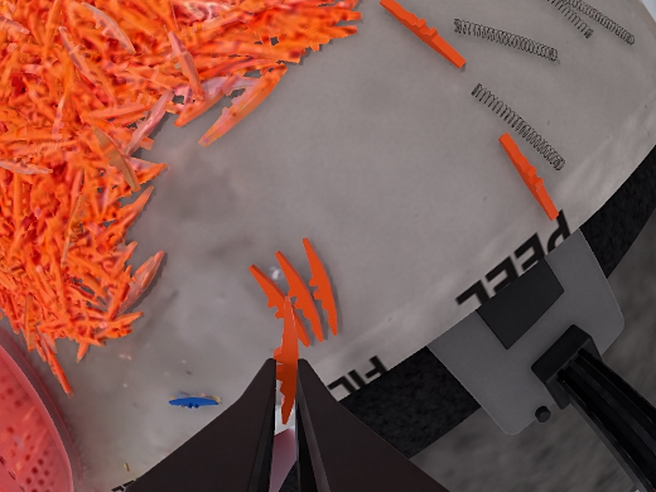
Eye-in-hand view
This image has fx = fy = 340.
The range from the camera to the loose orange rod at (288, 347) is 105 mm.
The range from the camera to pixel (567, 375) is 567 mm.
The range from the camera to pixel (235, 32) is 141 mm.
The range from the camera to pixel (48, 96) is 134 mm.
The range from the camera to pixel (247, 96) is 143 mm.
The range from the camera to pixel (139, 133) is 146 mm.
